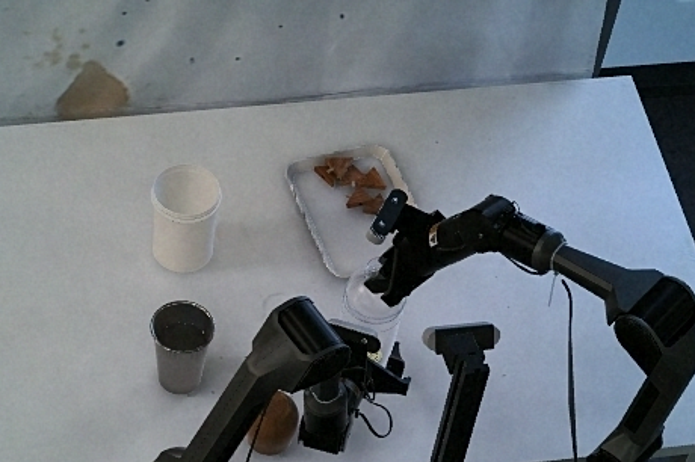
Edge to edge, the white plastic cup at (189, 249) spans 0.3 feet.
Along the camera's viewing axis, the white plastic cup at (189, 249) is 9.5 feet out.
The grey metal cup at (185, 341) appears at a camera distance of 9.0 feet.
